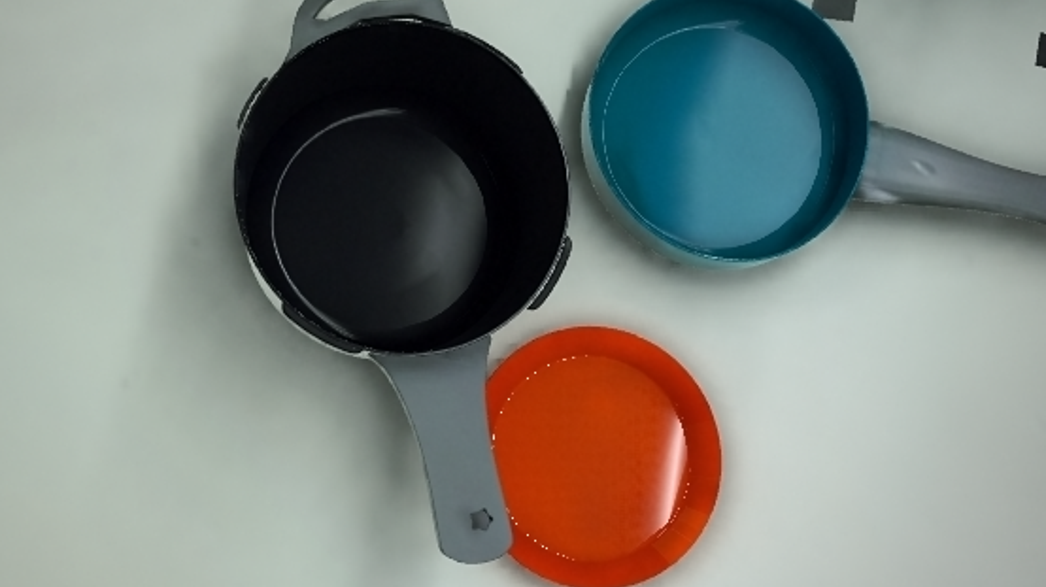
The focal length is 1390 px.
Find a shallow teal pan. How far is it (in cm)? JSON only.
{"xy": [742, 93], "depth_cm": 56.9}
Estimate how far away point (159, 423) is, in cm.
52.8
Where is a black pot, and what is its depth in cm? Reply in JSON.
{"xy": [389, 240], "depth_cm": 53.9}
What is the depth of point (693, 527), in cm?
52.7
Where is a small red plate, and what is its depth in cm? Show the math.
Location: (599, 465)
Endpoints: (589, 326), (626, 586)
Size in pixels = sqrt((626 - 589)**2 + (586 - 326)**2) = 263 px
Actual size ~ 9.9 cm
Distance = focal length * actual size / size in pixels = 1390 * 9.9 / 263 = 52.3 cm
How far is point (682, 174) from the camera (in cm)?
56.0
